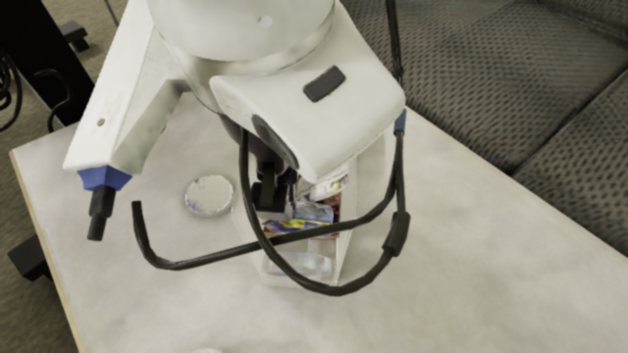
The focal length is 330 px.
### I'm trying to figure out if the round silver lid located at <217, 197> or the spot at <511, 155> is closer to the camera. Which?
the round silver lid located at <217, 197>

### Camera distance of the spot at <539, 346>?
around 0.350 meters

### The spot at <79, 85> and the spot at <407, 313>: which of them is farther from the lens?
the spot at <79, 85>

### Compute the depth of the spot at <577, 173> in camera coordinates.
around 0.577 meters

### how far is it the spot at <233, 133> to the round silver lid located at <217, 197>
around 0.241 meters

